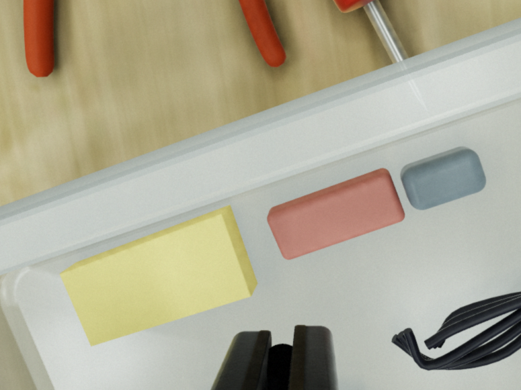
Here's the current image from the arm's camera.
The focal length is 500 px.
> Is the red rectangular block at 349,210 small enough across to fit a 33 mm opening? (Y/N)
Y.
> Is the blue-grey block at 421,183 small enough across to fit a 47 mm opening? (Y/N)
Y.
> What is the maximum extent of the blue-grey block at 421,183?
Approx. 31 mm.
